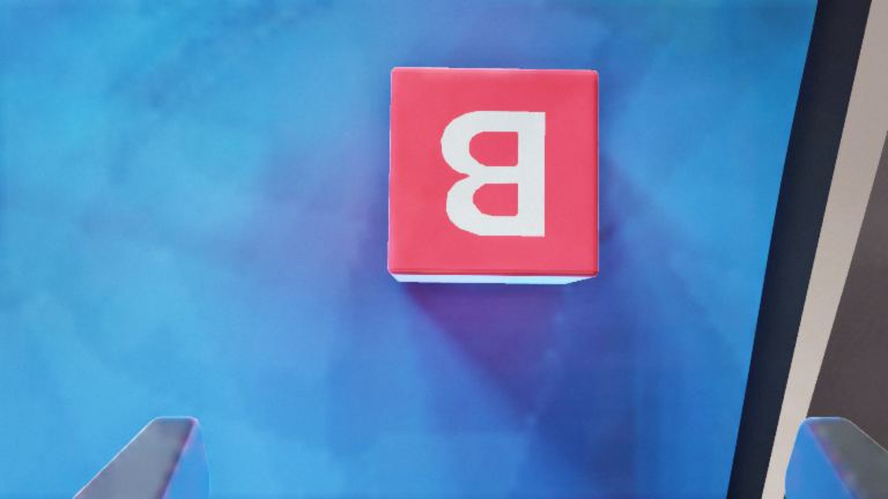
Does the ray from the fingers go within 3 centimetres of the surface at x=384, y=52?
yes
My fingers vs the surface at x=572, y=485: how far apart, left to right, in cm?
right by 1.6 centimetres
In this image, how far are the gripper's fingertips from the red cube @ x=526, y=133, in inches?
~2.1 inches
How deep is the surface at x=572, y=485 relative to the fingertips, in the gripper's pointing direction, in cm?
~4.2 centimetres
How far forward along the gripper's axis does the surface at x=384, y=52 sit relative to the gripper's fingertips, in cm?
~8.8 centimetres
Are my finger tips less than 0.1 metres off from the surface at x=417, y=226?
yes
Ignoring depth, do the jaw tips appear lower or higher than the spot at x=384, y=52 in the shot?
lower
